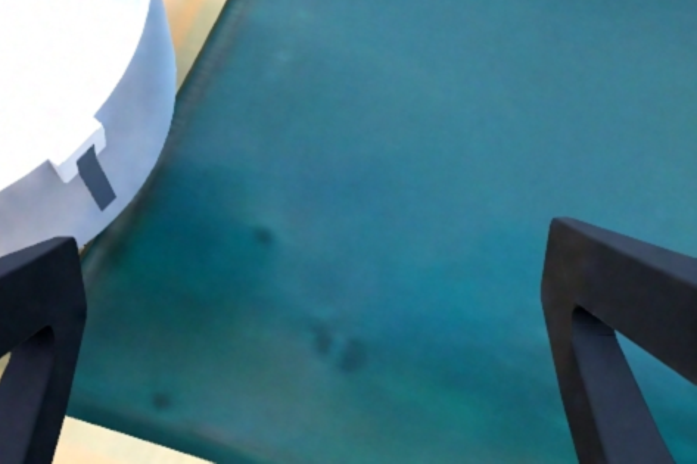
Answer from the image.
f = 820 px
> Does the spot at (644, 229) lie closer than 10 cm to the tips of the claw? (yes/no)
no
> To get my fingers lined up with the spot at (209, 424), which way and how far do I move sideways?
Should be 3.8 cm to the left.
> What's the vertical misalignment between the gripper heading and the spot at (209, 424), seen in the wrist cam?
Move 14.3 cm down.
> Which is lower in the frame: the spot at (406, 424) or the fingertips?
In the frame, the spot at (406, 424) appears lower than the fingertips.
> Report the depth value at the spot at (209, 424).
29.1 cm or so.
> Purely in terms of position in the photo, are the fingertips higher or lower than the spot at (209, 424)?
In the photo, the fingertips appear higher than the spot at (209, 424).
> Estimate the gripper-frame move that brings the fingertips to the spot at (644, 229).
You'd move 13.0 cm to the right, 9.8 cm down and 17.5 cm forward.
